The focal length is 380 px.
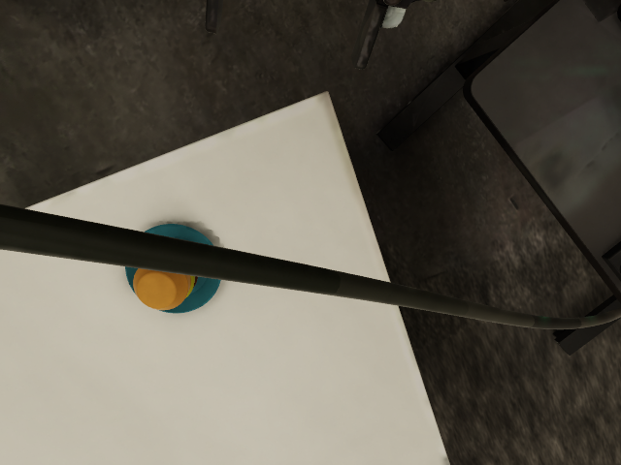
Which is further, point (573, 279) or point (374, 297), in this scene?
point (573, 279)

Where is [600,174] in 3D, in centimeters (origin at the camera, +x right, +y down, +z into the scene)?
(33.3, -6.6, 44.9)

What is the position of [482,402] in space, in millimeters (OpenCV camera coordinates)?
(638, 633, 1436)

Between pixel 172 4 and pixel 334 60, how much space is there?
471 mm

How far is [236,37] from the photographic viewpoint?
1067 mm

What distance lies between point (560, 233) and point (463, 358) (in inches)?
21.10

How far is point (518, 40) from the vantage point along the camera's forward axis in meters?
0.41

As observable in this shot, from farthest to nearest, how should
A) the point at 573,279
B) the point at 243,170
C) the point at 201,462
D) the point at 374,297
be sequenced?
the point at 573,279
the point at 201,462
the point at 243,170
the point at 374,297

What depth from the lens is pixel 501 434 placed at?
147.9cm

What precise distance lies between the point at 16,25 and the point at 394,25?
4.122 feet

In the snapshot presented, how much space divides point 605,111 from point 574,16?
10.8 cm

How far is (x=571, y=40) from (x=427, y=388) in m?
1.27

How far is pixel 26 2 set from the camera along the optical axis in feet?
3.32

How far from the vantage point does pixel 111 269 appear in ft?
1.28

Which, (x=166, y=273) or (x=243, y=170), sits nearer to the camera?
(x=166, y=273)

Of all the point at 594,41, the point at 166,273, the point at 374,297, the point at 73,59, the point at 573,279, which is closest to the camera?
the point at 374,297

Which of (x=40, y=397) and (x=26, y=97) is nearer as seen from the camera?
(x=40, y=397)

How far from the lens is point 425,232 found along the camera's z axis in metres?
1.25

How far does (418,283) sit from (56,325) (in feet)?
3.61

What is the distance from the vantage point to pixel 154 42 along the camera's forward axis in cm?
105.7

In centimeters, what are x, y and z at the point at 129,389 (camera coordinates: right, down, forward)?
(-20.6, 18.0, 42.8)

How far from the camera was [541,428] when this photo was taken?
4.863 ft

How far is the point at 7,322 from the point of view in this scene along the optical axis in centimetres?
39.8
